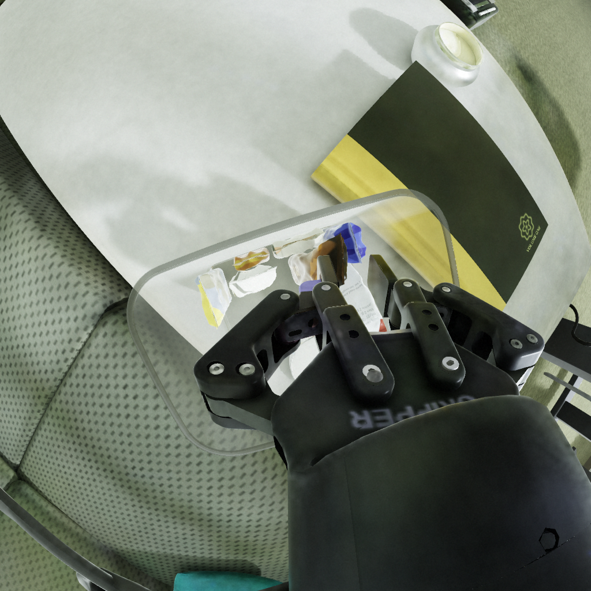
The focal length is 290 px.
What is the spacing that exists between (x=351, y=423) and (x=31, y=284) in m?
0.461

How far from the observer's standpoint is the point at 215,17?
206mm

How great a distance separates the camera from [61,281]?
30.4 centimetres

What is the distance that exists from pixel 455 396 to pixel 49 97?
0.448m

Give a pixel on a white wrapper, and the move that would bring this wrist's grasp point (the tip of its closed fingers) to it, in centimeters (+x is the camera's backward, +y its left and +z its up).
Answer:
(268, 276), offset (-1.1, 4.9, -0.4)

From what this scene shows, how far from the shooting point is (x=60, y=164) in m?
0.219

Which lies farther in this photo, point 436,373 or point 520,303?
point 520,303

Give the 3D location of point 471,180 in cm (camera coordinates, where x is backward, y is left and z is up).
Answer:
(-22.7, -16.8, 11.0)

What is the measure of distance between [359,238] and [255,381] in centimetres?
14.2

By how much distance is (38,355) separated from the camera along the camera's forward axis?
320mm

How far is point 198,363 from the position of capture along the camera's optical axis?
8.8 centimetres

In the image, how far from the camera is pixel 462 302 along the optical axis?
4.47 inches

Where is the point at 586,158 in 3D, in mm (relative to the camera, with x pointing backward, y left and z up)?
(-770, -1404, 661)

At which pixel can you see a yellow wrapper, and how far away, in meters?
[212, 297], 0.188 meters

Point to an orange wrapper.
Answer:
(252, 260)

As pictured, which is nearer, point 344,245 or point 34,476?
point 344,245

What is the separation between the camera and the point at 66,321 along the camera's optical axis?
0.317 meters

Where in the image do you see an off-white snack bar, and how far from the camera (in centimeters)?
[296, 243], 19.8 centimeters

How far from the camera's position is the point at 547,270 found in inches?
12.45

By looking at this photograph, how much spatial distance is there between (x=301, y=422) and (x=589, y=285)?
1.670m
